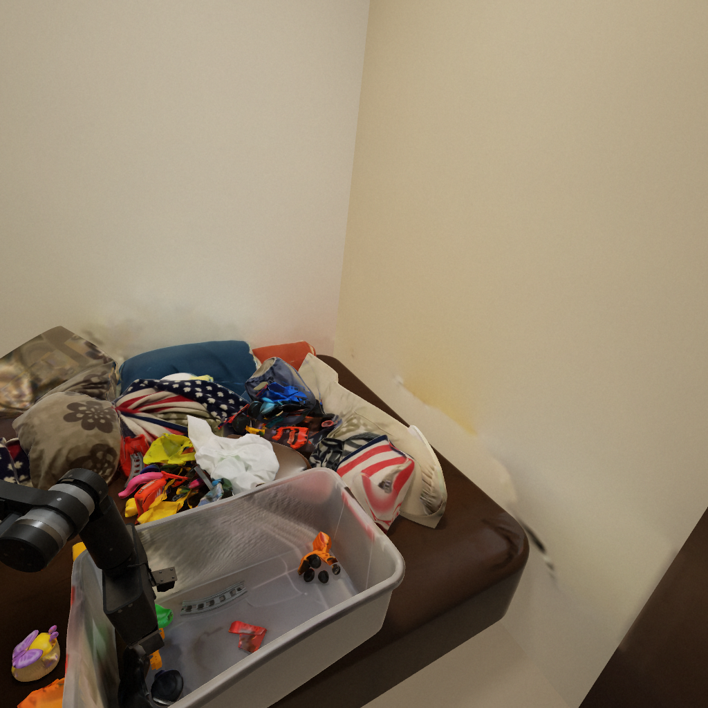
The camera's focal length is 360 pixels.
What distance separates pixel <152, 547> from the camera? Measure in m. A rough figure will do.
Pixel <152, 547> has a depth from the camera of 0.63 m.

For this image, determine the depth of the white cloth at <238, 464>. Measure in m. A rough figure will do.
The estimated depth of the white cloth at <238, 464> from the camera is 0.84 m.

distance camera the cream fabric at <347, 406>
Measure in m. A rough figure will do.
The cream fabric at <347, 406> appears at a camera distance of 1.07 m.

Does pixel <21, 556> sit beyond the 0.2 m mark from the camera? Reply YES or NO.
YES

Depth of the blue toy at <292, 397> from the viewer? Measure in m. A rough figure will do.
Along the camera's viewing axis, the blue toy at <292, 397> is 1.09 m out.

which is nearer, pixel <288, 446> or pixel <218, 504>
Of pixel <288, 446> and pixel <218, 504>, the lower depth value goes to pixel <218, 504>.

